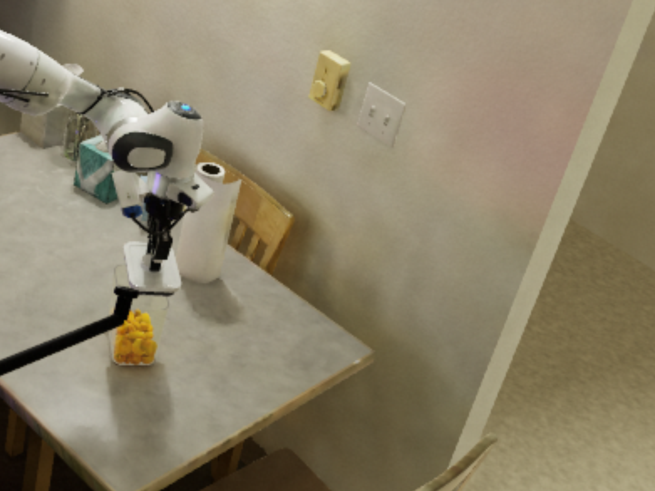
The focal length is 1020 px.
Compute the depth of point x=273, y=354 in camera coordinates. 2.29m
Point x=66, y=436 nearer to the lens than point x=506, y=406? yes
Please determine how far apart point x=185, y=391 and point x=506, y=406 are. 1.74m
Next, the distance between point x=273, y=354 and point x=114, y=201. 0.67m
